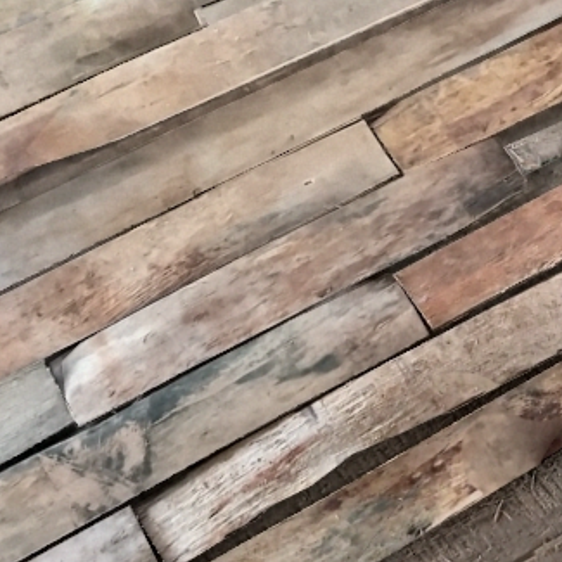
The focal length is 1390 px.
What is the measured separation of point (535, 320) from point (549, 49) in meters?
0.322

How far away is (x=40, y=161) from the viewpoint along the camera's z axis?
1.419 meters

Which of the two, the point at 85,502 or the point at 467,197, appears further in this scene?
the point at 467,197

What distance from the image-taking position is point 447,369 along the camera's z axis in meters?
1.357

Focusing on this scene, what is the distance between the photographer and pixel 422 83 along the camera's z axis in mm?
1484

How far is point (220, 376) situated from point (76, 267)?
0.605 ft

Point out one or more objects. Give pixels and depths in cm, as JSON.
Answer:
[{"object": "stained plank", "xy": [113, 447], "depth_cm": 131.1}, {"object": "weathered wooden plank", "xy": [184, 336], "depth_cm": 135.7}]

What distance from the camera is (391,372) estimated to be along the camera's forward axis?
1.351 m

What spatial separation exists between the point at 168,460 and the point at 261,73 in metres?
0.424

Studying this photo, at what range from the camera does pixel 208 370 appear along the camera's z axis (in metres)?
1.346

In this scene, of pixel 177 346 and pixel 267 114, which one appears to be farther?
pixel 267 114

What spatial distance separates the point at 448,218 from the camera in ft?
4.661

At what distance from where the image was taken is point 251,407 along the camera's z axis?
1.332 metres

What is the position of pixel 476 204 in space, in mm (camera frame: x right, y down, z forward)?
(202, -78, 1429)

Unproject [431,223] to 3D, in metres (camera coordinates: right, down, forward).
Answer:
(0.154, -0.058, 1.416)

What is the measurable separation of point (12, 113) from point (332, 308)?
39.7 cm

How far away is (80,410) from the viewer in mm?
1331
